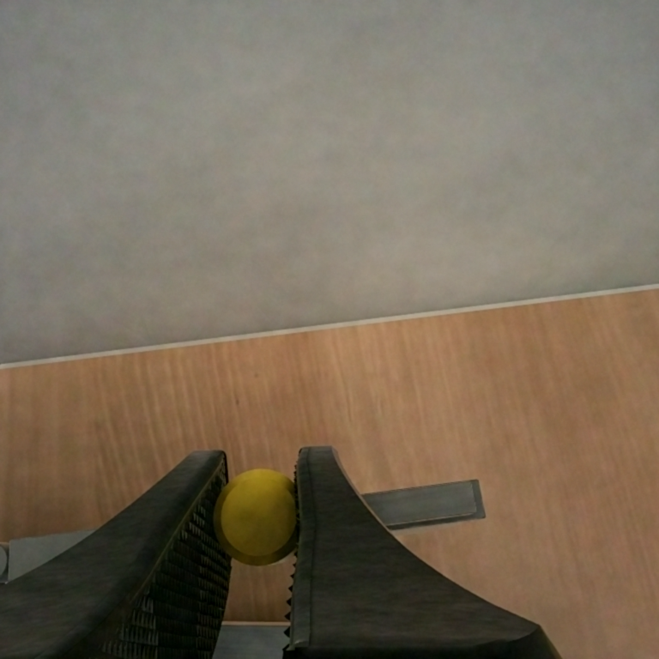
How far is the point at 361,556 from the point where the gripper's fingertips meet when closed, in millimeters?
48

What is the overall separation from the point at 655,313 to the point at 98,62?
0.237 meters

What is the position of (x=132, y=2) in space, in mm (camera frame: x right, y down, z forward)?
(-33, -55, 109)

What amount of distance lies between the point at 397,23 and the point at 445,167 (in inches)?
2.12

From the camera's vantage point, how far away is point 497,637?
0.166 ft

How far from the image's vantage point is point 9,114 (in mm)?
131

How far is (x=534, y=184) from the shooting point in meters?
0.183

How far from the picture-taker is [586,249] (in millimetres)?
231

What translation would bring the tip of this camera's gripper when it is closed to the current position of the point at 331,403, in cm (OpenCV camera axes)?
(1.2, 0.0, 13.9)

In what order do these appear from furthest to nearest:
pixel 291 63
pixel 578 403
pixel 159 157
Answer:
pixel 578 403
pixel 159 157
pixel 291 63

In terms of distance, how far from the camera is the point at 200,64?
12.4cm

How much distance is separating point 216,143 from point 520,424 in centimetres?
16.8

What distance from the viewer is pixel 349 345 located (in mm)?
267

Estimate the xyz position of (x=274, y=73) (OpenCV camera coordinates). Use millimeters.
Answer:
(-11, -51, 129)

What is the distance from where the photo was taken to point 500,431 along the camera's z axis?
25.4cm

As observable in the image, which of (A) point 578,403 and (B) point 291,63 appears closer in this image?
(B) point 291,63

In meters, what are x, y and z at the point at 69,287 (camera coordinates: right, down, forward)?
(-0.084, -0.013, 0.209)

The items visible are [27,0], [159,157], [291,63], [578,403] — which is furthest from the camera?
[578,403]

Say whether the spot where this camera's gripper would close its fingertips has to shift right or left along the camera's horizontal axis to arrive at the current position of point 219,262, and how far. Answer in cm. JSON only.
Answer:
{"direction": "left", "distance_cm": 2.4}

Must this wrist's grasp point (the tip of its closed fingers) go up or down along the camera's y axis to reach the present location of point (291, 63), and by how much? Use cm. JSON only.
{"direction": "up", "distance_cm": 8.2}

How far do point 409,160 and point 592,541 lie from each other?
0.163 meters

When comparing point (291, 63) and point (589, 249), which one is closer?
point (291, 63)

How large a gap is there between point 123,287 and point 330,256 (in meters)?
0.070

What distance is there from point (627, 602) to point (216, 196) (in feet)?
0.662

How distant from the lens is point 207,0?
0.111 metres

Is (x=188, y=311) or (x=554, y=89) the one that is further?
(x=188, y=311)

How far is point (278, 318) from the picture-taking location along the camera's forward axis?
25.8cm
